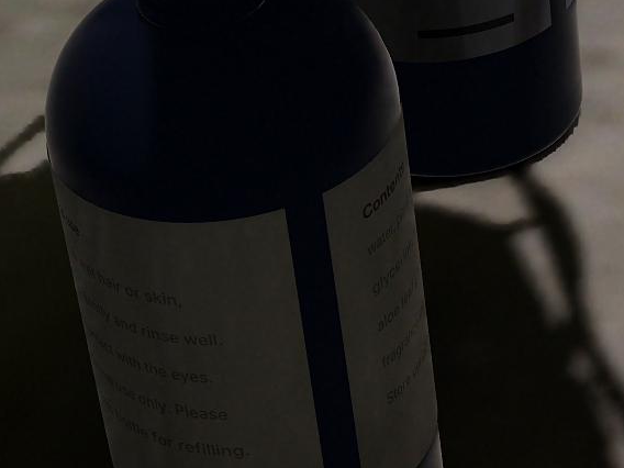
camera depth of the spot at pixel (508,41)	69.8 cm.
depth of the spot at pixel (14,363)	67.9 cm.
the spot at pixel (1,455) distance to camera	64.9 cm.
